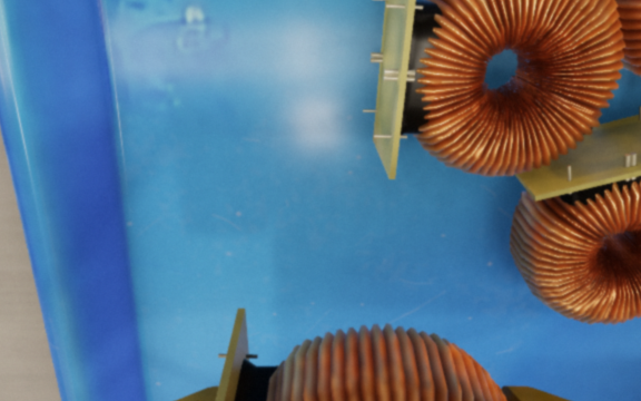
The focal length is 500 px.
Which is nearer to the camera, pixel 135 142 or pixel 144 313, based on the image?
pixel 135 142

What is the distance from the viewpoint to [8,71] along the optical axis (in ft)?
0.40

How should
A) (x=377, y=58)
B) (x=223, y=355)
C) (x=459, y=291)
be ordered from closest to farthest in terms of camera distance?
(x=223, y=355), (x=377, y=58), (x=459, y=291)

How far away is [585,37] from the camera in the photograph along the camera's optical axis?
115 millimetres

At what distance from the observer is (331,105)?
0.15 metres

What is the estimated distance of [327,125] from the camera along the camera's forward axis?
15.2 centimetres

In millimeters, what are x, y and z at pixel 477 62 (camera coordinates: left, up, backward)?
(-37, 32, -118)

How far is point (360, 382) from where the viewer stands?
86 millimetres

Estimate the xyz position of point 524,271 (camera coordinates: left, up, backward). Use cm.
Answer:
(-6.1, -2.1, -14.9)

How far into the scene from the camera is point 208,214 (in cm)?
16.5

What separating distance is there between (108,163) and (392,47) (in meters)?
0.09

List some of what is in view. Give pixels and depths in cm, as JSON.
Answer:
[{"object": "finished coil", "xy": [497, 15], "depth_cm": 11.2}]

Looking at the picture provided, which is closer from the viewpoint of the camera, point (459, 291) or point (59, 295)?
point (59, 295)

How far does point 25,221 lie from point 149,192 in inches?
1.43

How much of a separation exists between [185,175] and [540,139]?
0.339ft

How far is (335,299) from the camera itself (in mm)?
179

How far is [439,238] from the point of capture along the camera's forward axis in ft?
0.55
